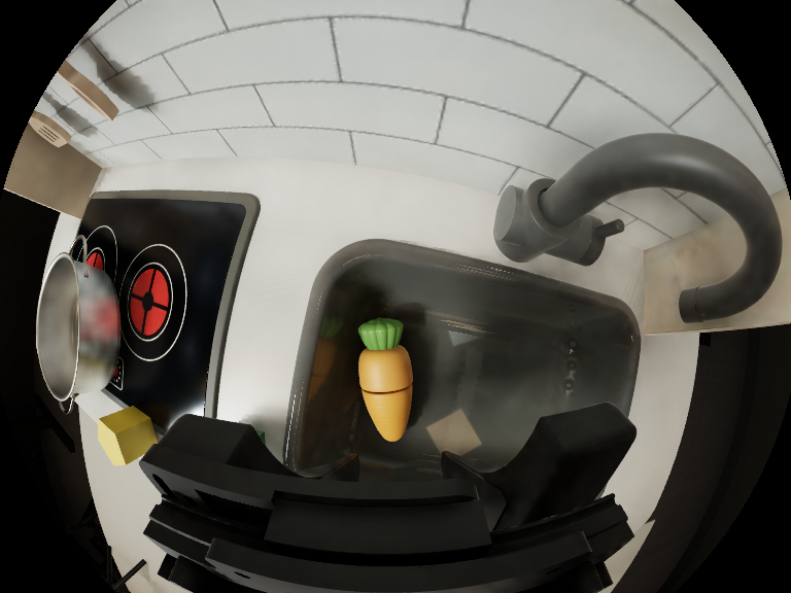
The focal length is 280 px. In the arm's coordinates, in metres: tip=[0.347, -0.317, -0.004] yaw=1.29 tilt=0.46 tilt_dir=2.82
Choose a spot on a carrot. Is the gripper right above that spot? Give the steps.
Carrot: pixel (388, 407)
Going straight down, the gripper lands at: (398, 432)
Offset right in the image ≈ -0.006 m
Offset up in the image ≈ 0.022 m
Image right, in the arm's axes = (cos(yaw), sin(yaw)) = (cos(1.29), sin(1.29)) = (0.277, 0.961)
Image up, in the arm's axes = (-sin(yaw), cos(yaw)) = (-0.961, 0.277)
Move = offset right × image right + offset up × image up = -0.006 × (0.277, 0.961) + 0.022 × (-0.961, 0.277) = (-0.023, 0.000) m
Target = tip + move = (0.347, -0.317) + (-0.023, 0.000) = (0.324, -0.317) m
Length of the move = √((-0.023)² + 0.000²) = 0.023 m
Lined up (within 0.02 m)? 0.023 ≥ 0.02, so no
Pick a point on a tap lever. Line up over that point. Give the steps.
Tap lever: pixel (588, 256)
Going straight down, the gripper lands at: (398, 432)
Offset right in the image ≈ 0.112 m
Offset up in the image ≈ 0.107 m
Image right, in the arm's axes = (cos(yaw), sin(yaw)) = (cos(1.29), sin(1.29)) = (0.277, 0.961)
Image up, in the arm's axes = (-sin(yaw), cos(yaw)) = (-0.961, 0.277)
Move = offset right × image right + offset up × image up = 0.112 × (0.277, 0.961) + 0.107 × (-0.961, 0.277) = (-0.072, 0.137) m
Target = tip + move = (0.347, -0.317) + (-0.072, 0.137) = (0.275, -0.180) m
Length of the move = √((-0.072)² + 0.137²) = 0.155 m
Lined up before moving (within 0.02 m)? 0.155 ≥ 0.02, so no
